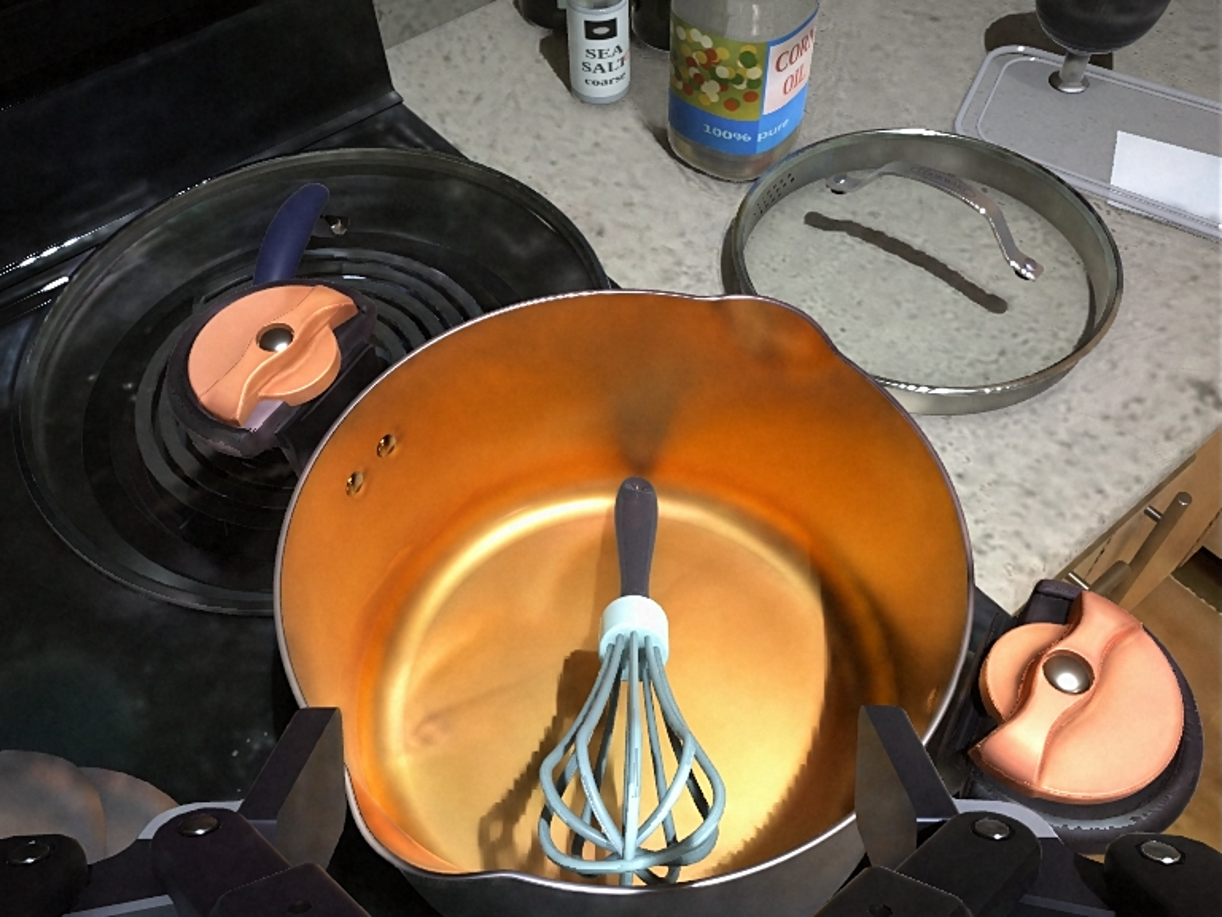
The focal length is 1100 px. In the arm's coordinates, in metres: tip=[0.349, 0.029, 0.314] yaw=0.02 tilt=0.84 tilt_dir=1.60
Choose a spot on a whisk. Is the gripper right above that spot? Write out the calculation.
Whisk: at (643, 628)
Spot straight below the gripper: below the image
Offset right in the image: about 0.011 m
Offset up in the image: about 0.099 m
Image right, in the arm's axes = (cos(yaw), sin(yaw)) = (cos(0.02), sin(0.02)) = (1.000, 0.020)
Image up, in the arm's axes = (-sin(yaw), cos(yaw)) = (-0.020, 1.000)
Move = offset right * image right + offset up * image up = 0.011 * (1.000, 0.020) + 0.099 * (-0.020, 1.000) = (0.009, 0.099) m
New position = tip + move = (0.349, 0.029) + (0.009, 0.099) = (0.358, 0.128) m
Length of the move = sqrt(0.009^2 + 0.099^2) = 0.099 m
Lined up (within 0.02 m)? 0.099 >= 0.02, so no
